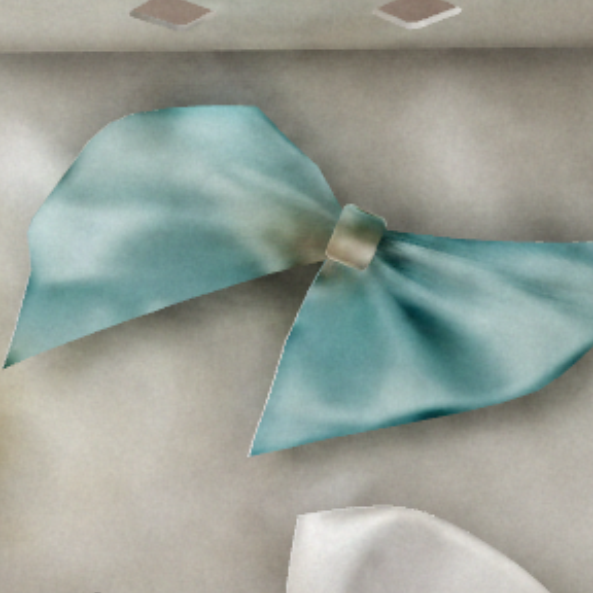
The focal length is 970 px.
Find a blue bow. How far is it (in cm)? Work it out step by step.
Position in the image: (99, 235)
Edges: (39, 206), (545, 385)
Size in pixels = sqrt((545 - 39)^2 + (385 - 206)^2) = 537 px
True size ≈ 5.4 cm
Depth = focal length * true size / size in pixels = 970 * 5.4 / 537 = 9.8 cm
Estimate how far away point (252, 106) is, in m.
0.105
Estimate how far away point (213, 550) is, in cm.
10.5
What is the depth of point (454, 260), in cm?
9.7
